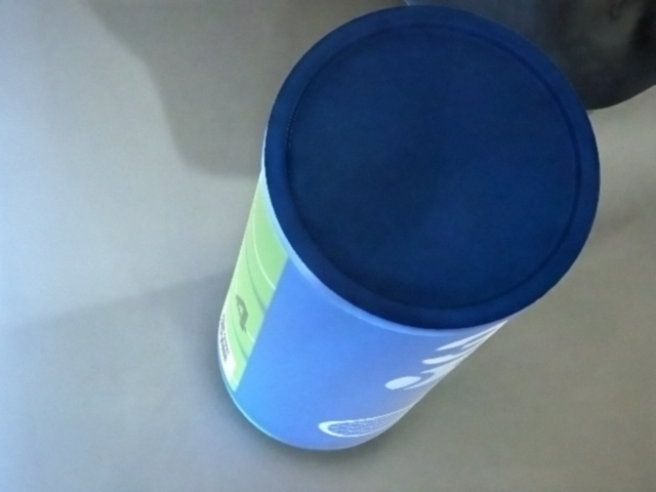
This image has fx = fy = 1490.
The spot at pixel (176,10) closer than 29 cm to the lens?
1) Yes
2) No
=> 2
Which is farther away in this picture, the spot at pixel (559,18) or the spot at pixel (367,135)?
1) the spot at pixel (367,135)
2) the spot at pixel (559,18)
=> 2
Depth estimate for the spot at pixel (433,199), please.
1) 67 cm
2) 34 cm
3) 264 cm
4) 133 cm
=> 2
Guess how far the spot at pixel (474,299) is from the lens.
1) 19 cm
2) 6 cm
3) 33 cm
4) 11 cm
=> 3
